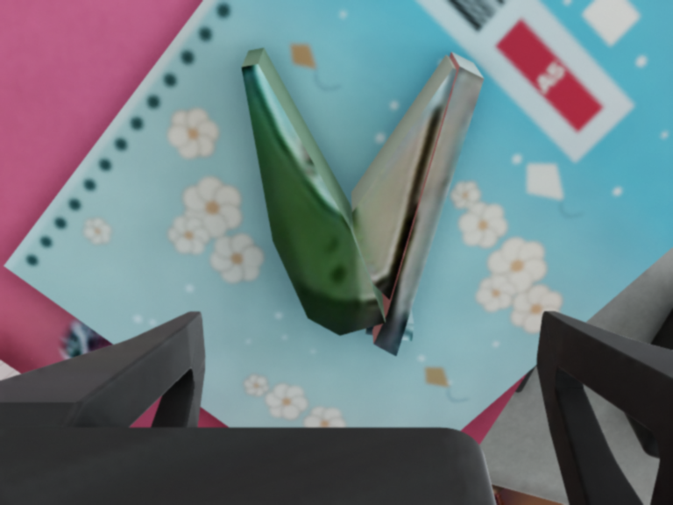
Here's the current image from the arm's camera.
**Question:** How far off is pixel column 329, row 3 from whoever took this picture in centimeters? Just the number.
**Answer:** 21.4

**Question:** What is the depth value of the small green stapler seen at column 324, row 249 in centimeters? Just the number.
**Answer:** 22.5

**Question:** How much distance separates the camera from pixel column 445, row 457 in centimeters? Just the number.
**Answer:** 9.3

